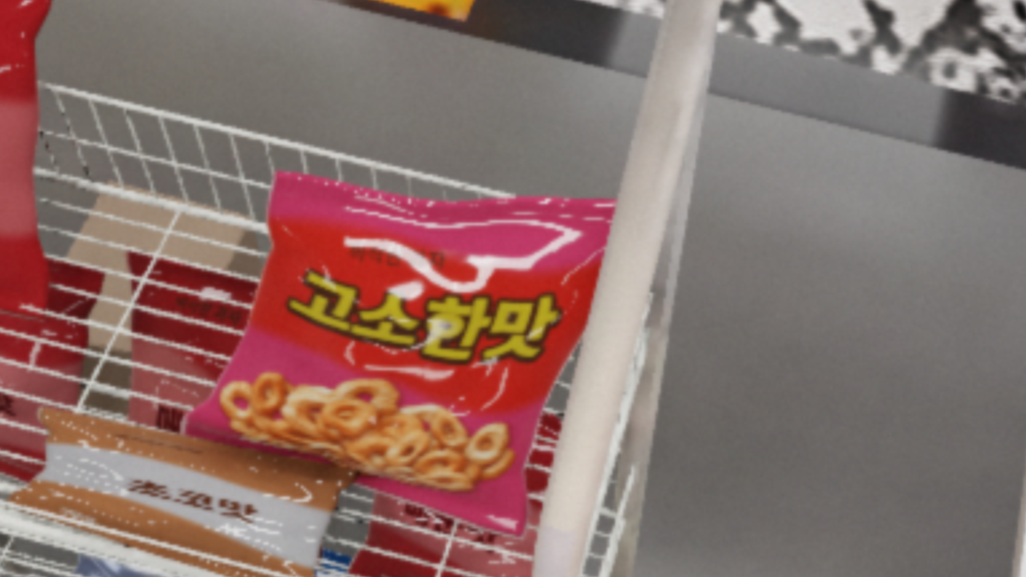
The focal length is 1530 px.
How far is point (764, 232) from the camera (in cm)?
221.0
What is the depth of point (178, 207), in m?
1.030
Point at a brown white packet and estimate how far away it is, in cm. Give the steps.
Position in the image: (127, 479)
Endpoints: (46, 453), (327, 523)
Span in pixels = √((327 - 46)² + (523 - 453)²) = 290 px
Actual span ≈ 18.0 cm
Depth = focal length · actual span / span in pixels = 1530 · 18.0 / 290 = 95.0 cm
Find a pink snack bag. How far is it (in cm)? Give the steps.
Position in the image: (452, 326)
Endpoints: (260, 280), (563, 368)
Span in pixels = √((563 - 260)² + (368 - 280)²) = 316 px
Actual span ≈ 18.1 cm
Depth = focal length · actual span / span in pixels = 1530 · 18.1 / 316 = 87.6 cm
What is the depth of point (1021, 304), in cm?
217.6
